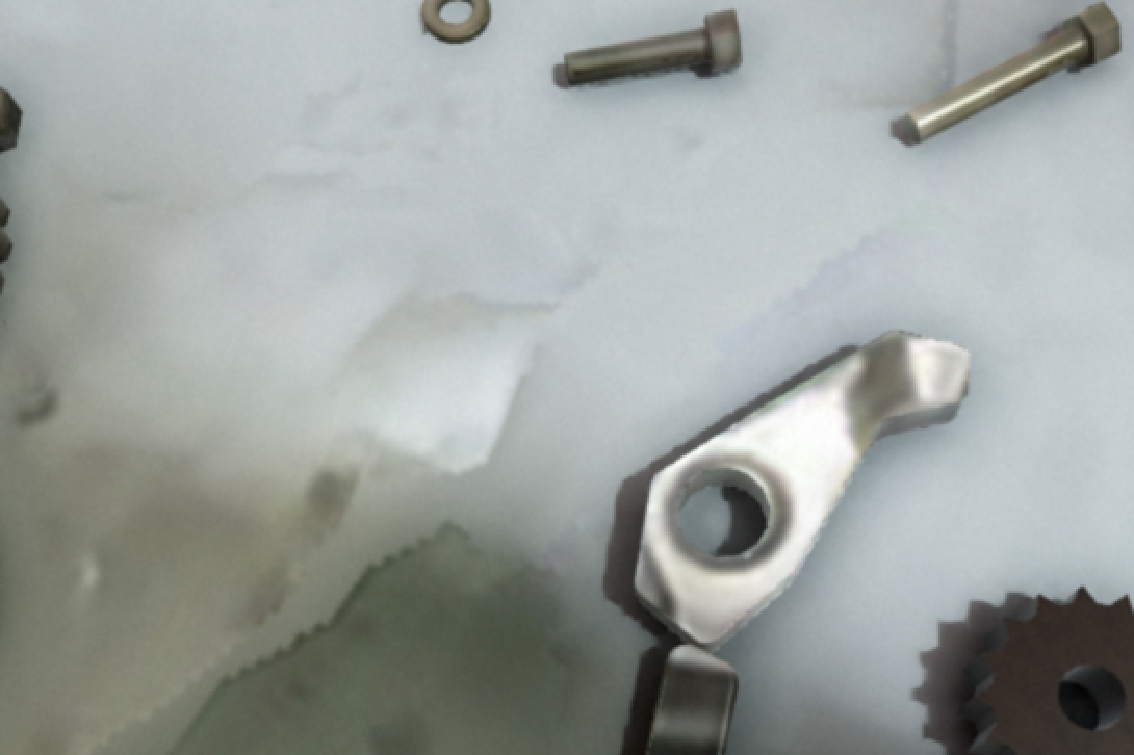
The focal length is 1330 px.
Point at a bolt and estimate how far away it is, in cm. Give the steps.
Position in the image: (978, 94)
Edge pixels: (905, 129), (1119, 22)
Span in the image = √((1119 − 905)² + (129 − 22)²) = 239 px
Physical span ≈ 3.8 cm
Distance = focal length × physical span / span in the image = 1330 × 3.8 / 239 = 21.1 cm
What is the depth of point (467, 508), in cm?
20.8
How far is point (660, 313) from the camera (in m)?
0.215
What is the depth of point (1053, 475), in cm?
20.4
